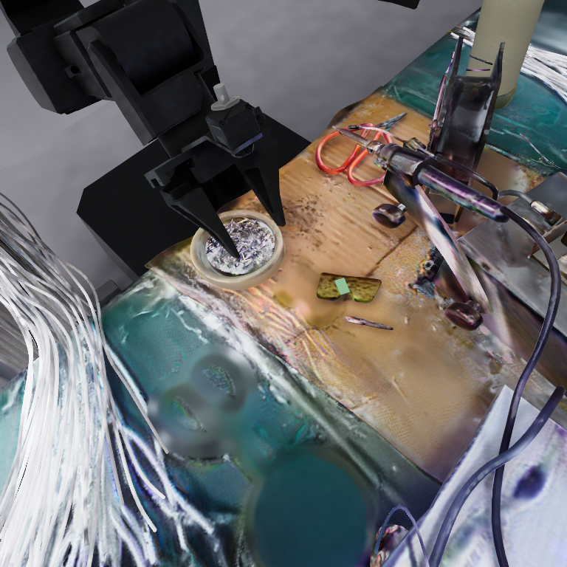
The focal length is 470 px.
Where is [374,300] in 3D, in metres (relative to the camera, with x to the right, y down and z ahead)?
(0.090, 0.017, 0.460)

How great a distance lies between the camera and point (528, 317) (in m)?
0.374

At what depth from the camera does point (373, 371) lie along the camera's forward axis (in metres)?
0.423

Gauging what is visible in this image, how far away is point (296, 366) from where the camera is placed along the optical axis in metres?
0.433

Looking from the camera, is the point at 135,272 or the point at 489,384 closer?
the point at 489,384

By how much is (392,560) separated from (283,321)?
0.228m

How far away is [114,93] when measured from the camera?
14.48 inches

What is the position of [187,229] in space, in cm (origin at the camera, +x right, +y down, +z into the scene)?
(-24.6, -13.8, 120.3)

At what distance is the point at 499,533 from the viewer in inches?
11.23

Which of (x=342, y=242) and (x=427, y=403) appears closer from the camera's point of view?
(x=427, y=403)

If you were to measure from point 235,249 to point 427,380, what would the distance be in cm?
20.5

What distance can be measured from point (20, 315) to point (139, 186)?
0.894m

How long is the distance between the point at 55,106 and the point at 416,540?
0.533m

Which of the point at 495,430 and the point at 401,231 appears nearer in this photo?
the point at 495,430

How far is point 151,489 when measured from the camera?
0.389m

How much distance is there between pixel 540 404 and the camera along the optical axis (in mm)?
393

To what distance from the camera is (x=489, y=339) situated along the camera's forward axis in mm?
427
